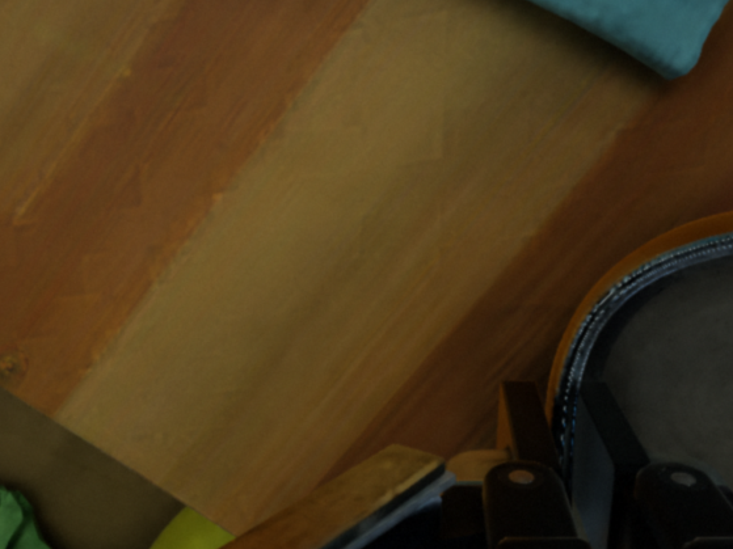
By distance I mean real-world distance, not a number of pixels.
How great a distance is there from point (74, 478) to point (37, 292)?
139mm

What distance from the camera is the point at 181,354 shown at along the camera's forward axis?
198 millimetres

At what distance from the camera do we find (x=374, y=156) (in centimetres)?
18.3

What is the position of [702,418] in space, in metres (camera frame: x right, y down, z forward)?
(0.074, 0.032, 0.180)

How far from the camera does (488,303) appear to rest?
192mm

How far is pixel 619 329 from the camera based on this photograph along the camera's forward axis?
0.175 meters

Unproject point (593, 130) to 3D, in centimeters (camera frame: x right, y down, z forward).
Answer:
(4.9, -3.1, 18.0)

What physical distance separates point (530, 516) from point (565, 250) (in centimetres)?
8.7

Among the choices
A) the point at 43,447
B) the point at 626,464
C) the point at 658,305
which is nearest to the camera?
the point at 626,464

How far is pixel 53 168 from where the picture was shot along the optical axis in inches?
7.35

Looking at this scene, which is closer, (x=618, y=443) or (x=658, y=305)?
(x=618, y=443)

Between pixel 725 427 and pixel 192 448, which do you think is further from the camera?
pixel 192 448

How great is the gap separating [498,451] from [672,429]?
0.058 metres

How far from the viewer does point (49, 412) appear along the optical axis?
0.668ft

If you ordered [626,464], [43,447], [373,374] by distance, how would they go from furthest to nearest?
[43,447] > [373,374] > [626,464]

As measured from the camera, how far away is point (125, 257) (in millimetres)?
192

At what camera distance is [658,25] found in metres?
0.160

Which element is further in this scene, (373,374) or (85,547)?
(85,547)

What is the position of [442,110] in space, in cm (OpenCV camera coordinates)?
(1.6, -3.5, 18.0)

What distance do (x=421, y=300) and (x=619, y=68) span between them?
2.63 inches

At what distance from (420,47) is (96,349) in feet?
0.328

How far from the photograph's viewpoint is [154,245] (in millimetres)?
191

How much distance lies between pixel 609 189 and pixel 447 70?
4.4 cm
